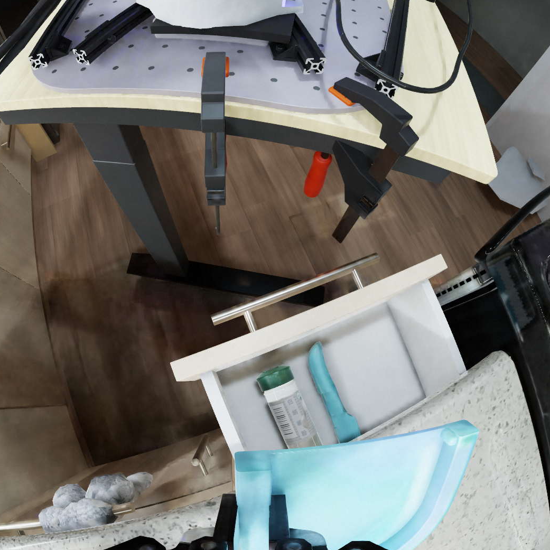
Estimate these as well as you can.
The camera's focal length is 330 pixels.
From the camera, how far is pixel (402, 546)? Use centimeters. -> Roughly 12.9 cm
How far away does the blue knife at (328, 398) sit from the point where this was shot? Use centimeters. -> Roughly 37.2 cm
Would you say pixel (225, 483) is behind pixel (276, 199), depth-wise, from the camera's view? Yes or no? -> No
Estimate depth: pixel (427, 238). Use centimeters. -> Roughly 130.1 cm
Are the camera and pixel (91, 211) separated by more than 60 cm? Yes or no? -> Yes
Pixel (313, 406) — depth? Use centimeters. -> Roughly 37.7 cm
